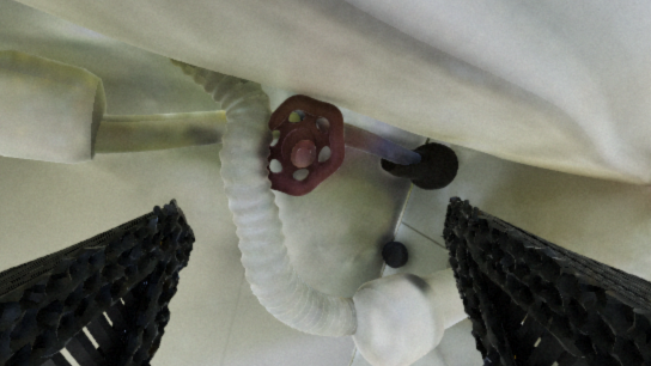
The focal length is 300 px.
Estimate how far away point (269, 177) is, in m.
0.178
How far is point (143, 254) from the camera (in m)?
0.070
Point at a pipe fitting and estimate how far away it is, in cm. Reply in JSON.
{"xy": [7, 96], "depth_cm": 12.4}
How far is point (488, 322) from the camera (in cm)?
7.1
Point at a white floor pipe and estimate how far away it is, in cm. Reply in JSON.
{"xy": [423, 315], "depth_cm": 22.0}
